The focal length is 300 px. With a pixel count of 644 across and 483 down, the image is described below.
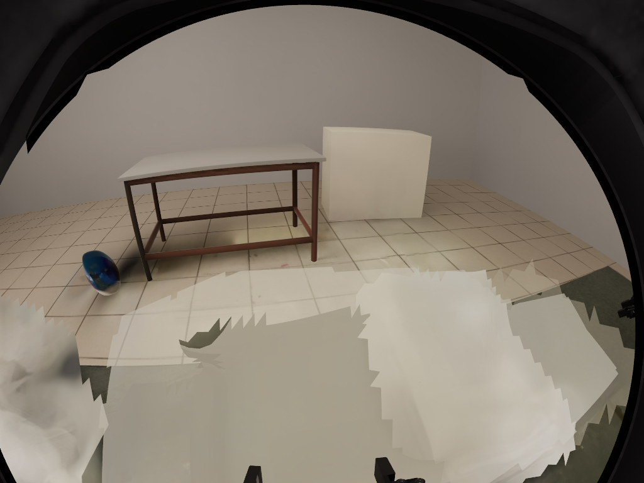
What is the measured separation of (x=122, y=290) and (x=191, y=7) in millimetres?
2074

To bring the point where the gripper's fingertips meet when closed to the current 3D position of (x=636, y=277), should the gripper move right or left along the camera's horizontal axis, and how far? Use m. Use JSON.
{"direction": "right", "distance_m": 0.018}

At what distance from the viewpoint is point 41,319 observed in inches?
14.65

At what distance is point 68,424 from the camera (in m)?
0.235

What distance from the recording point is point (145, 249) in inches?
67.82

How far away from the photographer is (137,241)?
160.2cm

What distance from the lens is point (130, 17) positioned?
12 mm

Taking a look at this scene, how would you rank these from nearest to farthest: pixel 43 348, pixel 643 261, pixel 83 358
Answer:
1. pixel 643 261
2. pixel 43 348
3. pixel 83 358

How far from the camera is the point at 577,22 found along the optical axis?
0.013 m

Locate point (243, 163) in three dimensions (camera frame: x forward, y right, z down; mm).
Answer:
(1588, -430, -430)

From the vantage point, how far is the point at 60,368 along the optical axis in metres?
0.316

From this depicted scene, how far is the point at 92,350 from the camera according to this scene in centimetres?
115.3

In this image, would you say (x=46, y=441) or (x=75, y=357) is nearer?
(x=46, y=441)

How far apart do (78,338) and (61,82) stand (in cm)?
183.9

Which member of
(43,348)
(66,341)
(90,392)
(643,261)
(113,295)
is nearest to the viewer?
(643,261)

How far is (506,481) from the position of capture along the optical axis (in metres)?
0.214

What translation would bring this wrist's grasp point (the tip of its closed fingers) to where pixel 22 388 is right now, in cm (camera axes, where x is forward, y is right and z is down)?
(8.4, -41.2, 5.9)

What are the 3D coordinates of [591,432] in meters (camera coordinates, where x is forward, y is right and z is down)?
(0.245, 0.383, 0.272)

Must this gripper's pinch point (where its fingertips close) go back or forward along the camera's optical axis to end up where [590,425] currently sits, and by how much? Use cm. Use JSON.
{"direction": "forward", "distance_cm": 10.5}

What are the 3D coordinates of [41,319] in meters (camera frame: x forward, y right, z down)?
(0.371, -0.513, 0.142)

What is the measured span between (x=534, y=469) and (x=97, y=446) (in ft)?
1.644

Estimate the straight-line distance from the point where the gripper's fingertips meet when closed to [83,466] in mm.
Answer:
288

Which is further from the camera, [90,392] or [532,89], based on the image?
[90,392]

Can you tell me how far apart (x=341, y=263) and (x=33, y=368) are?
1.833 m

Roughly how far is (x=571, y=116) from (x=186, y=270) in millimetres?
2100

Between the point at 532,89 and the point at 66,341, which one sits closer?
the point at 532,89
